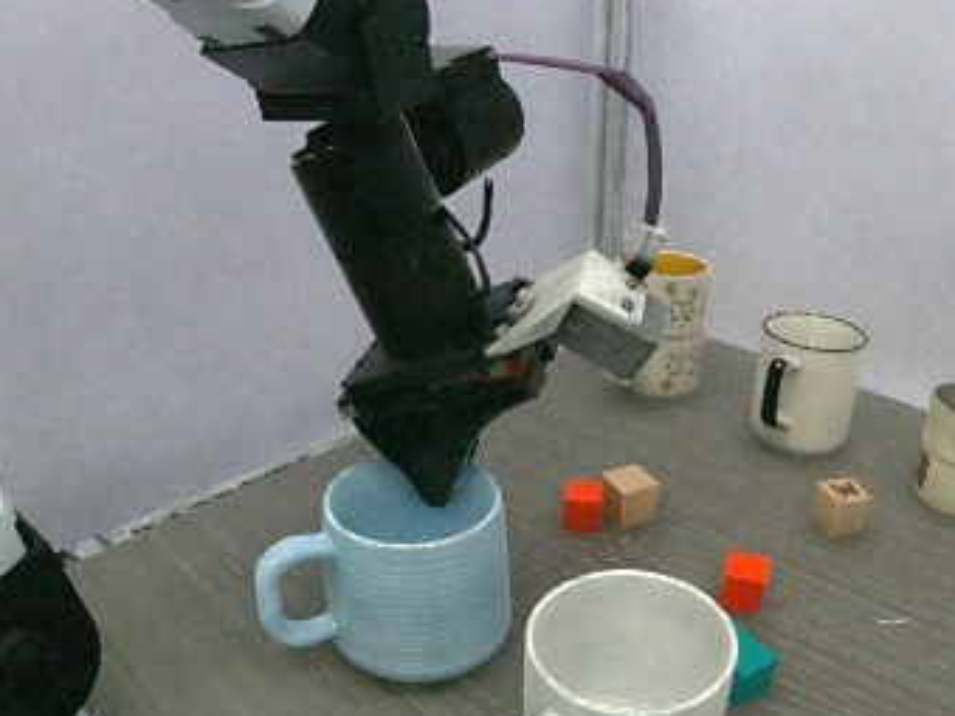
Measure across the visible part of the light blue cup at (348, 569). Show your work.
Real span ≈ 12.5 cm
Edges: (257, 569), (506, 569)
Span in the image = 506 − 257 = 249 px
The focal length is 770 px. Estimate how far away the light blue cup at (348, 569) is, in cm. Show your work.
Depth = focal length × real span / span in the image = 770 × 12.5 / 249 = 38.7 cm
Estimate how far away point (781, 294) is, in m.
0.81
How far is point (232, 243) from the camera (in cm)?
58.5
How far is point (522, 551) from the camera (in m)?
0.50
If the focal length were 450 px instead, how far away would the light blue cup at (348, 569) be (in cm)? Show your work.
Depth = focal length × real span / span in the image = 450 × 12.5 / 249 = 22.6 cm
